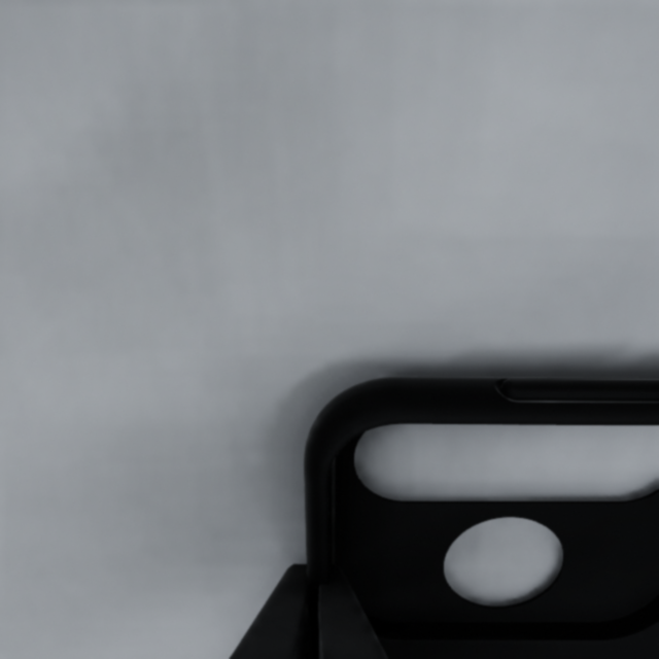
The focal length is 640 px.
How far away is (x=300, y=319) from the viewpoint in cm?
9.4

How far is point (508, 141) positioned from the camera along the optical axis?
85mm

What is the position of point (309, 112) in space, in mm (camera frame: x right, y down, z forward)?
(-3, -28, 83)

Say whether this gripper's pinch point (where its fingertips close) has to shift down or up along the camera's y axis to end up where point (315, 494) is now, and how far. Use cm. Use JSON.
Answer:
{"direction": "up", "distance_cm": 2.2}

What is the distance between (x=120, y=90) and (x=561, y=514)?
93mm

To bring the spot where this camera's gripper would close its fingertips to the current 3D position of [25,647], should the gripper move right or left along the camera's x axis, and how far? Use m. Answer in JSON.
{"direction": "left", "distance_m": 0.055}

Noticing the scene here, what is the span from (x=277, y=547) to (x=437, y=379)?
0.045m

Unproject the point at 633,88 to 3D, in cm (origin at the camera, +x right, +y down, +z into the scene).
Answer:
(3.9, -3.1, 8.2)

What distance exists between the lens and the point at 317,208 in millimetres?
88

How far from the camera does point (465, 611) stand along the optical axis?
4.51 inches

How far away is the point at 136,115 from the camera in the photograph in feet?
0.272

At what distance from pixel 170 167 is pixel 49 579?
0.077 metres

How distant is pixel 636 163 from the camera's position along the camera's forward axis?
8.6 centimetres

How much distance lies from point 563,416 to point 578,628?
5.4 cm

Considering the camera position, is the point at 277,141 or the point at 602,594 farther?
the point at 602,594

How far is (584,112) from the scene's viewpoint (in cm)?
8.3

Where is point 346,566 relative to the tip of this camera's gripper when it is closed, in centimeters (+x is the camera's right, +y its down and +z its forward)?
(0.5, -0.4, 0.2)

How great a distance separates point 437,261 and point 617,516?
5.4 cm

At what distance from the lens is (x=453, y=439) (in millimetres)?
102

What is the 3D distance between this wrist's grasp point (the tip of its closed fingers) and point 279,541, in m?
0.011

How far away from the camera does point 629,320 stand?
0.310 ft

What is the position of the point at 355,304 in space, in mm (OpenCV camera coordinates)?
(4, -4, 93)

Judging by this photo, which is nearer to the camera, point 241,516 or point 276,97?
point 276,97

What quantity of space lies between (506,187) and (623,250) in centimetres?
2.0

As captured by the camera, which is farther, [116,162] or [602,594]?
[602,594]
